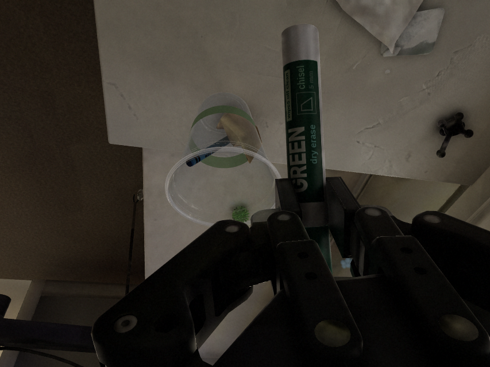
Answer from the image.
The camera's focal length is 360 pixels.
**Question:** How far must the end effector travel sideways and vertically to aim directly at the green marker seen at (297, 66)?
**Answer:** left: 0.5 cm and up: 6.0 cm

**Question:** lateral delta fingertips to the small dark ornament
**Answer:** right: 19.5 cm

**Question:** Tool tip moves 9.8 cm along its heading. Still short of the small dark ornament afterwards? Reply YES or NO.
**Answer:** YES

